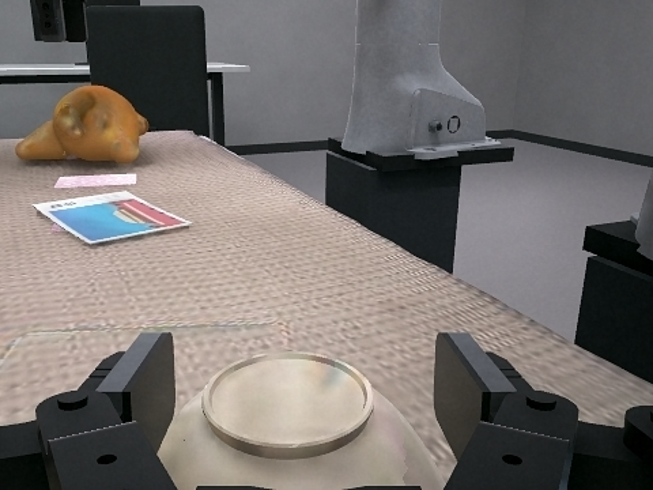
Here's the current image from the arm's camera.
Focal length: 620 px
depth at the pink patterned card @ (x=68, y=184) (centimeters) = 68
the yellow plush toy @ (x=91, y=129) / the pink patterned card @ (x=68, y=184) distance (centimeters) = 11
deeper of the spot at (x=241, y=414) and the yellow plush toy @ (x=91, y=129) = yellow plush toy @ (x=91, y=129)
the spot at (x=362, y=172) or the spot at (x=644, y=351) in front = spot at (x=644, y=351)
